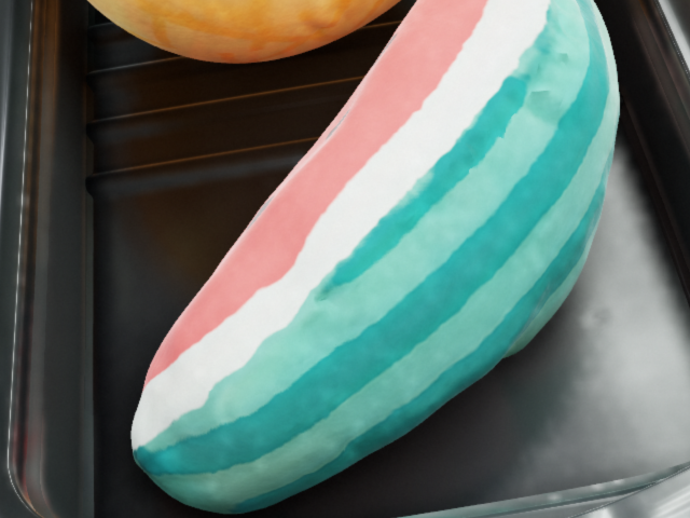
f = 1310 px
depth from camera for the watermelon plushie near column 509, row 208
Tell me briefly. In camera coordinates, the watermelon plushie near column 509, row 208 has a depth of 21.9 cm.
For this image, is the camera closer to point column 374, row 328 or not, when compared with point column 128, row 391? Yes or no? Yes.
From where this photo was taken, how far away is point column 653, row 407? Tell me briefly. In camera coordinates, point column 653, row 407 has a depth of 23.7 cm.
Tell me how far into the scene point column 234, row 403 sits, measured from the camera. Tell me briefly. Point column 234, row 403 sits 21.0 cm from the camera.
